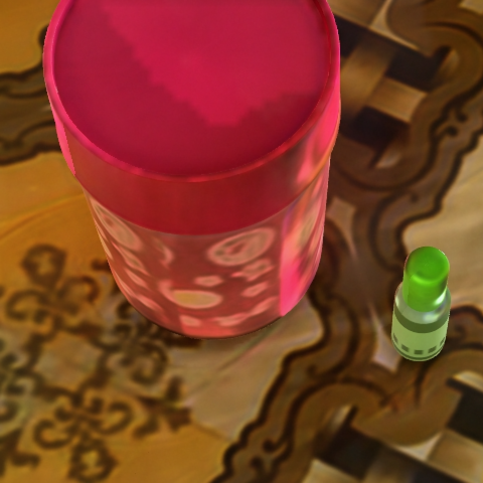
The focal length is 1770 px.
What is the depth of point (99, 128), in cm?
75.5
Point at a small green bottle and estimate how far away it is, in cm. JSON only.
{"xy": [426, 344], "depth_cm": 88.9}
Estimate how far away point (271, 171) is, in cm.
75.1
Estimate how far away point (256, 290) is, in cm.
86.3
